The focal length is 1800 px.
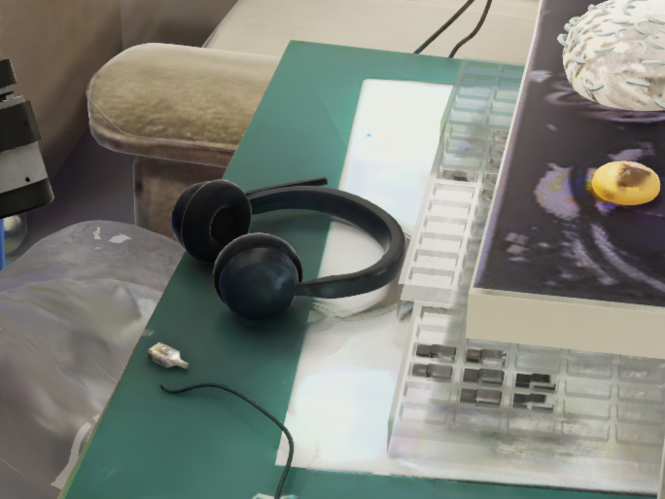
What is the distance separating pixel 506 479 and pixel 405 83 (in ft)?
2.032

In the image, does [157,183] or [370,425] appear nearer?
[370,425]

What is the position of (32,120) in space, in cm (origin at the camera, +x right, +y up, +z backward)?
(-20.5, 8.8, -123.3)

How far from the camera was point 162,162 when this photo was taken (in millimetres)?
2177

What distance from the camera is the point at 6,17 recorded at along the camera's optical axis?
2.815m

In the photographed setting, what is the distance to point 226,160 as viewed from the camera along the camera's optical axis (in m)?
2.118

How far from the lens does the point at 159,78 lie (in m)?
2.168

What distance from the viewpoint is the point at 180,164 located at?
2172 millimetres

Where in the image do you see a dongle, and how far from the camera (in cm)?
[418, 369], 130.5 cm

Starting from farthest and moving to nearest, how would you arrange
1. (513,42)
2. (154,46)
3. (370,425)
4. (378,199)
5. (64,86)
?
(64,86)
(513,42)
(154,46)
(378,199)
(370,425)

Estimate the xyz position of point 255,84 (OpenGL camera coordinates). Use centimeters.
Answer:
(-9.2, 19.7, -215.6)

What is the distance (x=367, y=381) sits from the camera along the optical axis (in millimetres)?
1349

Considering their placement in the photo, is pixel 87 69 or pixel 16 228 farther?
pixel 87 69

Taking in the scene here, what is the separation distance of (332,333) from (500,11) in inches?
63.72

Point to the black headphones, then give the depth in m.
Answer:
(218, 209), 1.468 m

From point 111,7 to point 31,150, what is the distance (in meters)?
2.172

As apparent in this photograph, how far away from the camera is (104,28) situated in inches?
131.04

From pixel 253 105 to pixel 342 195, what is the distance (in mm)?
611

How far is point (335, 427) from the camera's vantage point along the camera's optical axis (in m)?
1.300
